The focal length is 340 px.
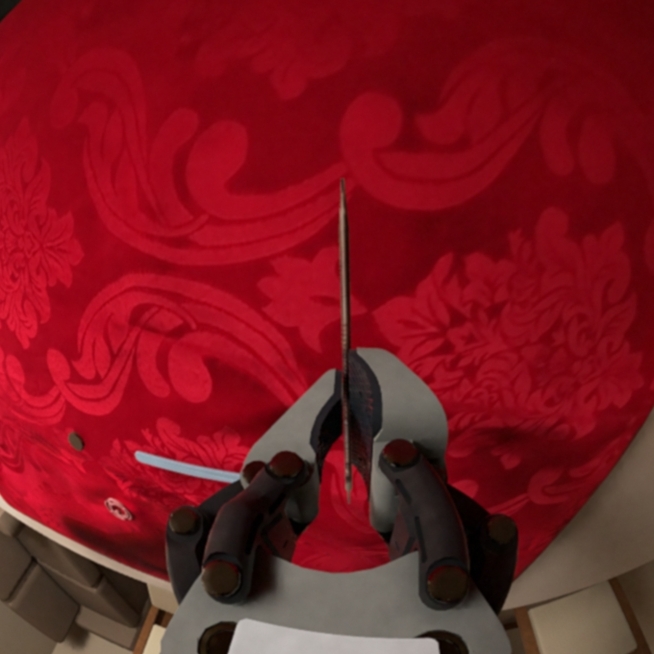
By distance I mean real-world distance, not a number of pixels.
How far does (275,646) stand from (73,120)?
25.4cm

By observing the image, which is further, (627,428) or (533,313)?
(627,428)

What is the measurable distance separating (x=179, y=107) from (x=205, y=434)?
196 millimetres

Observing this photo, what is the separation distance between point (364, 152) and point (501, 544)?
15.8cm

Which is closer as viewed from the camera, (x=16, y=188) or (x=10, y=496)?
(x=16, y=188)

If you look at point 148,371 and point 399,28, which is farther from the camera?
point 148,371

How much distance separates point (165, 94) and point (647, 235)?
29.1 centimetres

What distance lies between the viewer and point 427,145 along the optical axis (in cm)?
13.8

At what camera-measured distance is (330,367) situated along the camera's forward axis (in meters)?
0.183

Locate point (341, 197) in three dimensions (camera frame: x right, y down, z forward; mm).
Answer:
(5, -41, 104)

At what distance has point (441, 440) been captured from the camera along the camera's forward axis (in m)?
0.084

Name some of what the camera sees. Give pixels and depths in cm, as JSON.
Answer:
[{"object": "light grey tweezers", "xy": [235, 476], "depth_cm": 21.5}]

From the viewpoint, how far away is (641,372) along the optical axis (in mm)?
168

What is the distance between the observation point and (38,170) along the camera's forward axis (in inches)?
5.92

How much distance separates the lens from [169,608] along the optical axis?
104.8cm

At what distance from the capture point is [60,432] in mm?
233

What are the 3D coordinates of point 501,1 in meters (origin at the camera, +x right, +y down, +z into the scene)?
(0.090, -0.169, 0.102)

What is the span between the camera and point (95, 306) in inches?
7.09
